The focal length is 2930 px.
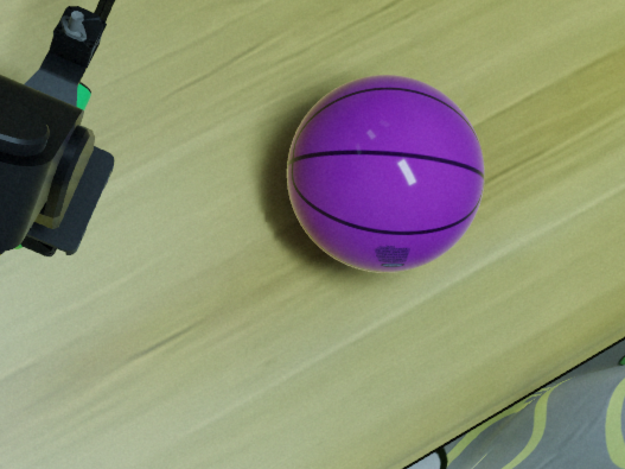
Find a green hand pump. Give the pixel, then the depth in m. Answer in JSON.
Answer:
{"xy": [108, 1], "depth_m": 1.856}

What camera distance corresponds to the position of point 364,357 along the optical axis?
6.565 feet

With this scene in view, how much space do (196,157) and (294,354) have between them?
0.15 meters

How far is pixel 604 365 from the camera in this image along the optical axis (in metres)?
2.16

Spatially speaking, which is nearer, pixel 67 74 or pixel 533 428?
pixel 67 74

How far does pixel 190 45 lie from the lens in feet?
6.47

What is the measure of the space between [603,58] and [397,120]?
0.852 feet

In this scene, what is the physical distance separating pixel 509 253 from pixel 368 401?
0.15 meters

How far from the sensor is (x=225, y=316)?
6.445 ft

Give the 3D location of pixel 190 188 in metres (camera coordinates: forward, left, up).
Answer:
(1.963, 0.082, 0.031)

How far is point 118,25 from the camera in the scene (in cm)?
195.3

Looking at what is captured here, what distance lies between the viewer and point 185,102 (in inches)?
77.44

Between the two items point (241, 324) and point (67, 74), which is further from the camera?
point (241, 324)

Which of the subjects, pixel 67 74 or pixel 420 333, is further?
pixel 420 333

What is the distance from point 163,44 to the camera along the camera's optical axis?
196.4cm

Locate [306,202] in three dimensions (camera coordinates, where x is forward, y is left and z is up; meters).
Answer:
(1.912, 0.004, 0.021)

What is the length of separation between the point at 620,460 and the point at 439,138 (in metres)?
0.24

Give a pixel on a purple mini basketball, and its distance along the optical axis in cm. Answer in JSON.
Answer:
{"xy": [412, 202], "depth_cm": 188.6}

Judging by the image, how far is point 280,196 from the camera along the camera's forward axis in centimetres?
198.8
